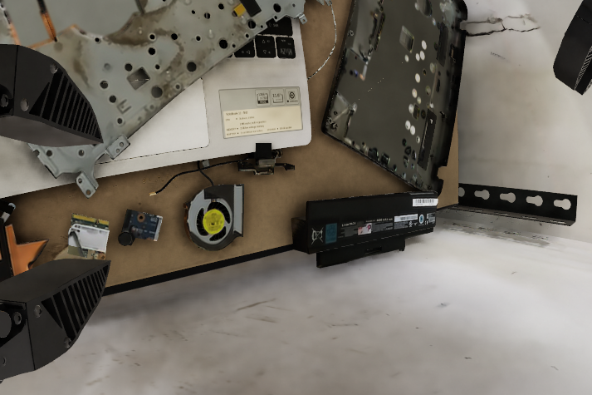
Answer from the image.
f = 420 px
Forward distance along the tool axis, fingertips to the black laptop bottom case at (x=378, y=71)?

10.3 inches.

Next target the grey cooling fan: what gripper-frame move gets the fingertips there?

1.1 inches to the right, 0.3 inches down, 5.3 inches forward.

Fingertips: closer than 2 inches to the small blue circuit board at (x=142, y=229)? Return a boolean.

False

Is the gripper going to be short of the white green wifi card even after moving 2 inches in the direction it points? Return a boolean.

True

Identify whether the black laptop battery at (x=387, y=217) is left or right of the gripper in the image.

Right.

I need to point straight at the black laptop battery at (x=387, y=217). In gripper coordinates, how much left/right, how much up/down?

7.0 inches to the right, 0.8 inches down.

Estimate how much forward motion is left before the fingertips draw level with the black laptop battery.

9.9 inches.

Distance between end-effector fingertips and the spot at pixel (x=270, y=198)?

7.5 inches.

